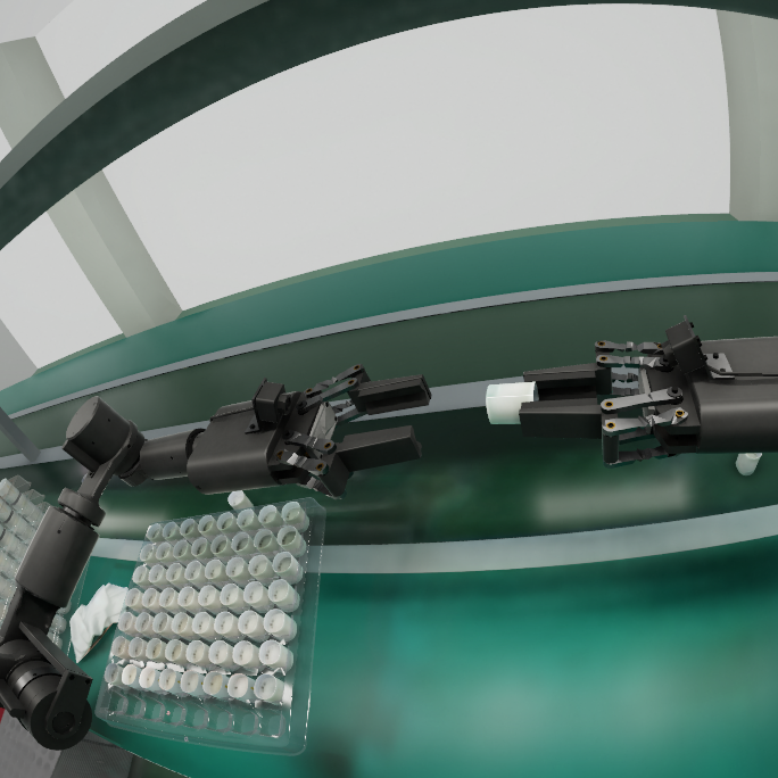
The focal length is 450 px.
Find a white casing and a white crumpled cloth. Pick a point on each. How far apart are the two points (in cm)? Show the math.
White casing: at (507, 402), depth ~ 30.6 cm
White crumpled cloth: at (106, 597), depth ~ 61.5 cm
Offset in the image plane ~ 58.8 cm
Depth offset = 61.5 - 30.6 = 30.9 cm
Straight-line distance = sqrt(offset in the image plane**2 + depth offset**2) = sqrt(58.8**2 + 30.9**2) = 66.4 cm
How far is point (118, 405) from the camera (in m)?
1.132
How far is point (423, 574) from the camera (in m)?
0.514
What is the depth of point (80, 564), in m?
0.394
